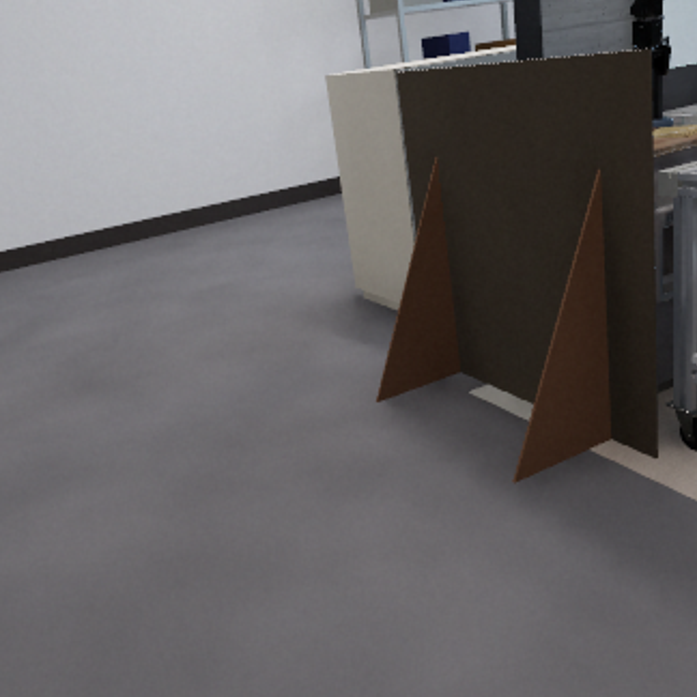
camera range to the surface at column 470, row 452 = 156 centimetres
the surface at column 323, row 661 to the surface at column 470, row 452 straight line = 59 centimetres
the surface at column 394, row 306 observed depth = 247 centimetres
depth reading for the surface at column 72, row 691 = 110 centimetres
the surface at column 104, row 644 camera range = 118 centimetres
